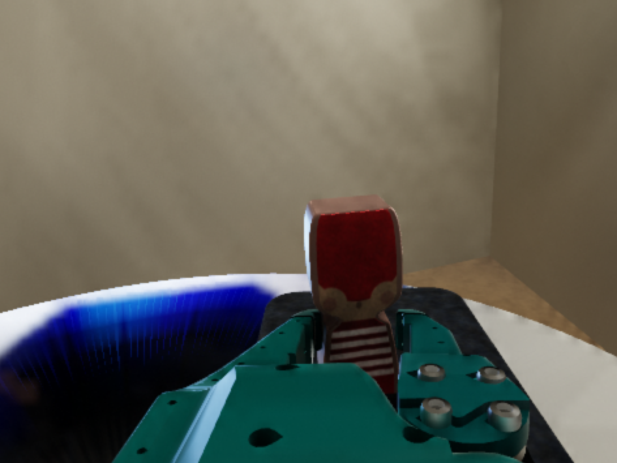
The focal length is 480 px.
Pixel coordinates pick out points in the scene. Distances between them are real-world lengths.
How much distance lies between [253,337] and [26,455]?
17.8 centimetres

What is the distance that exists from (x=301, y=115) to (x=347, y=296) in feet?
6.495

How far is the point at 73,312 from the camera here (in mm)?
519

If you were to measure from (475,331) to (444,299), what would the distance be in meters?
0.040

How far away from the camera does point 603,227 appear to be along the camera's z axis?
1.671 m

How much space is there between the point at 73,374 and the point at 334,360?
0.325 m

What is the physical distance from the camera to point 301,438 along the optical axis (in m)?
0.070

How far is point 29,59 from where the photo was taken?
165.5 centimetres

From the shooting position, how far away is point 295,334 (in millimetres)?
138

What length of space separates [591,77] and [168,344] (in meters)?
1.808

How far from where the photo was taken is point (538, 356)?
1.303 feet

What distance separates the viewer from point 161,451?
82 millimetres

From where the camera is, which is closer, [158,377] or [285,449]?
[285,449]

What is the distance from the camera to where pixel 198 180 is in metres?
1.974

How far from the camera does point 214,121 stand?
1.931 metres

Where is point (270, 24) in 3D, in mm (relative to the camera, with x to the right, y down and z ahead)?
(-145, -849, 1902)

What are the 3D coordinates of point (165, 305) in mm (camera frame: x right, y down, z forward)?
(-142, 72, 524)

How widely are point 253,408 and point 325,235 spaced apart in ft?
0.238

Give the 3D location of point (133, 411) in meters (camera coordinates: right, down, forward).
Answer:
(-0.117, 0.121, 0.365)
